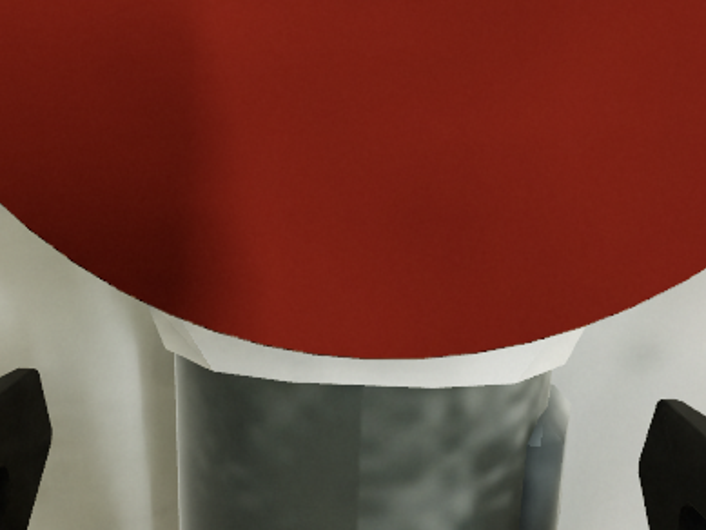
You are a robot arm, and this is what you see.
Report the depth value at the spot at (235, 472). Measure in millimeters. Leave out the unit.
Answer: 110
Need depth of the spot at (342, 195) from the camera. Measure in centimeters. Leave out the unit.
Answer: 6.9
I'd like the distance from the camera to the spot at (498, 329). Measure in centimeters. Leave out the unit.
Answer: 7.2
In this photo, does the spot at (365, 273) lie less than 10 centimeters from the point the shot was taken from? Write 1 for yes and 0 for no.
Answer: 1
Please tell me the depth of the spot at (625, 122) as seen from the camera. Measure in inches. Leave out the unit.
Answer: 2.7
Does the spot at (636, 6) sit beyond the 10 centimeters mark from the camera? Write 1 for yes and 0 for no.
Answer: 0
